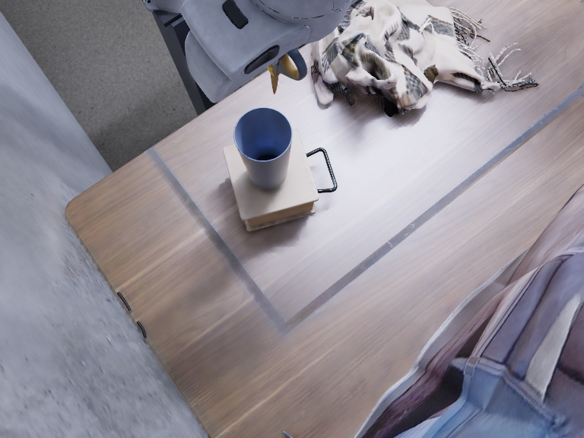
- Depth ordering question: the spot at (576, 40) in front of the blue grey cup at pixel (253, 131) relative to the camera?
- No.
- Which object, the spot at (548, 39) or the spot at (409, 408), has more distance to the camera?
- The spot at (548, 39).
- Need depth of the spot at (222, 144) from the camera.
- Roughly 0.952 m.
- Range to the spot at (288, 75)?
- Roughly 0.491 m.
